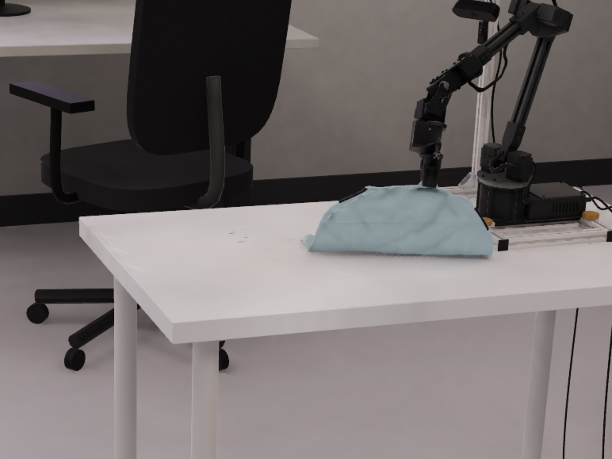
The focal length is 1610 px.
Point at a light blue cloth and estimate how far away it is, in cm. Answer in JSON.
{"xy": [411, 207], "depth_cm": 266.2}
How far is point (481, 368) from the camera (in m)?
4.261
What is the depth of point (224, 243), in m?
2.716
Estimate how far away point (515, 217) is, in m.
2.862
